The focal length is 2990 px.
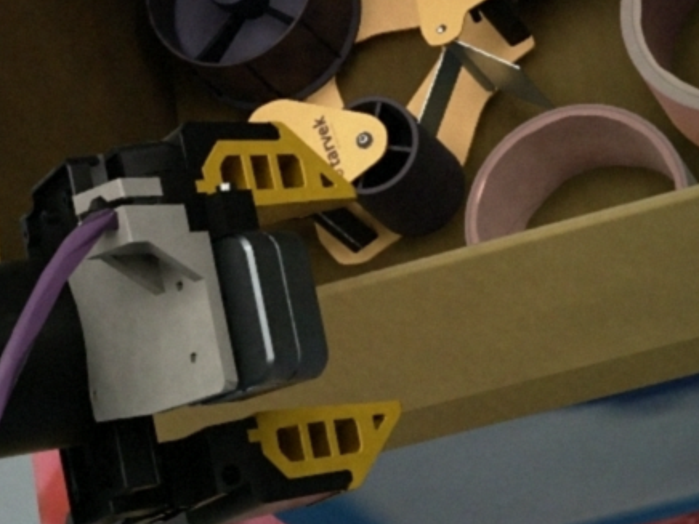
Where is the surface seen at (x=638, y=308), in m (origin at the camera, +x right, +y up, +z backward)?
(0.097, -0.016, -1.006)

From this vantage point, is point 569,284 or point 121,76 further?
point 121,76

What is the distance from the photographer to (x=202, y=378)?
2.633ft

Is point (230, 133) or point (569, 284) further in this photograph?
point (569, 284)

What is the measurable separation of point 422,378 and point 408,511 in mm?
202

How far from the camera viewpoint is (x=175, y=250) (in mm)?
796

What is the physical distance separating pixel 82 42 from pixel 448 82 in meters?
0.139

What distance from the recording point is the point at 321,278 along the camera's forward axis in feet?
3.835

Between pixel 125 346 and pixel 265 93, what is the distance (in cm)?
37.4

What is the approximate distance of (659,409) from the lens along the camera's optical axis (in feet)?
3.840

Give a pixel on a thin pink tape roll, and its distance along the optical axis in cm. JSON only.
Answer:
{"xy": [517, 156], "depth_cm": 111.1}

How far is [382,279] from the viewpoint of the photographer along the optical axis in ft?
3.091

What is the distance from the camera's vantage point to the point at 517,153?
1.110m

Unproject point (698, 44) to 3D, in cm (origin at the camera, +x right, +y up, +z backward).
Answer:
(13.4, 8.4, -114.6)

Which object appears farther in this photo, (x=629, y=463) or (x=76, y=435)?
(x=629, y=463)

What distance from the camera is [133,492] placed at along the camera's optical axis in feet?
2.856

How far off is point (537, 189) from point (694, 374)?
0.093 m

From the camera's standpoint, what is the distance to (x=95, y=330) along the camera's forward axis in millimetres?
841
